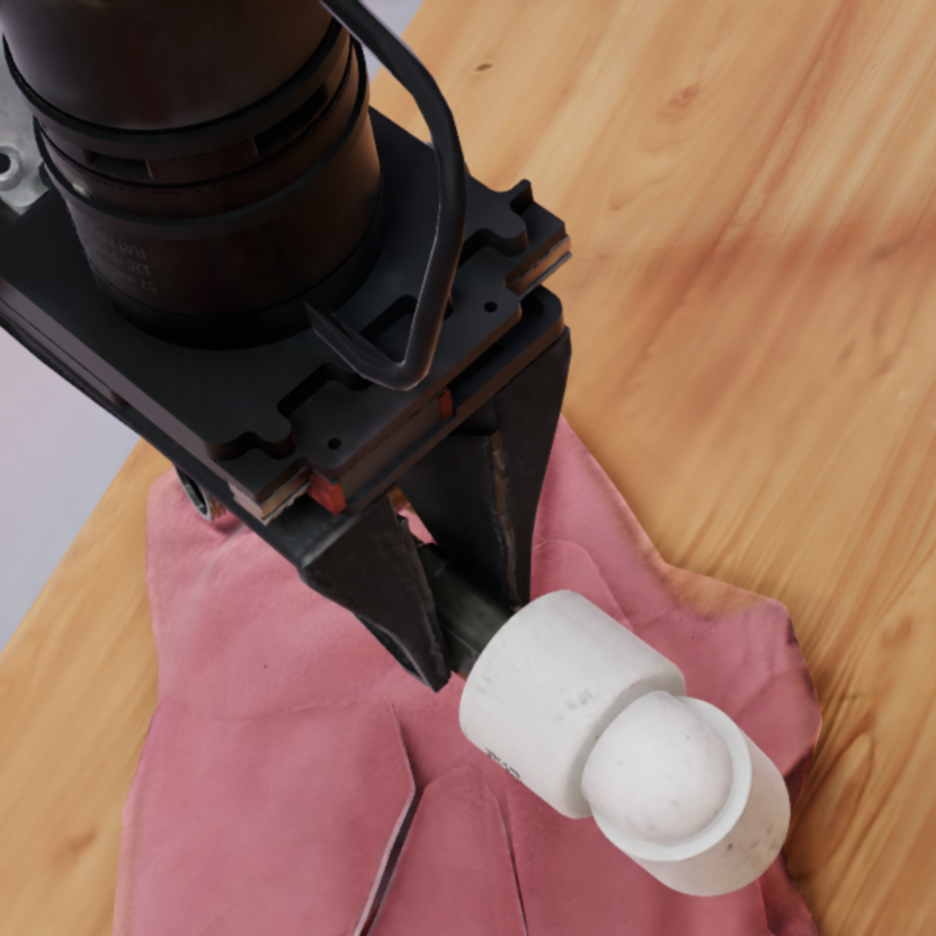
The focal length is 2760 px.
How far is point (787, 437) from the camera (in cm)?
80.6
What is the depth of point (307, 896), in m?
0.740
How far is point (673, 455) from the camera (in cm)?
82.8
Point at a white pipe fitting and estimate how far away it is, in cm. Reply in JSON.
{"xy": [570, 683], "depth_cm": 53.9}
